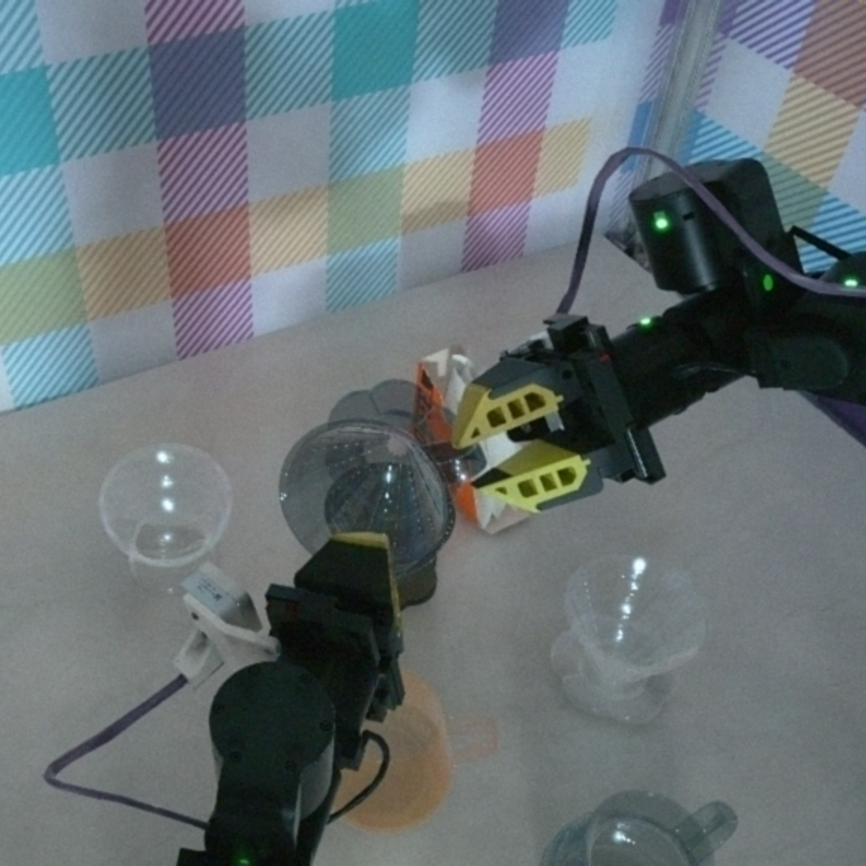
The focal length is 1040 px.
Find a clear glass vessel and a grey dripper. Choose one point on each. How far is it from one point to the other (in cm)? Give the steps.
Clear glass vessel: at (181, 514), depth ≈ 81.4 cm
Grey dripper: at (349, 495), depth ≈ 66.2 cm
Gap across the image ≈ 12.5 cm
Depth gap = 81.4 - 66.2 = 15.2 cm
Total distance = sqrt(gap across the image^2 + depth gap^2) = sqrt(12.5^2 + 15.2^2) = 19.7 cm
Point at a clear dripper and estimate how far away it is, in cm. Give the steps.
Position in the image: (611, 614)
Edges: (610, 716), (652, 561)
Span in the image = sqrt((652 - 610)^2 + (716 - 561)^2) = 161 px
True span ≈ 12.3 cm
Distance from the camera = focal length * true span / span in the image = 1040 * 12.3 / 161 = 79.5 cm
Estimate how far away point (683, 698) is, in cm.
81.1
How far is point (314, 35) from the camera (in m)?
0.922
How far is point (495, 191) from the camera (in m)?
1.145
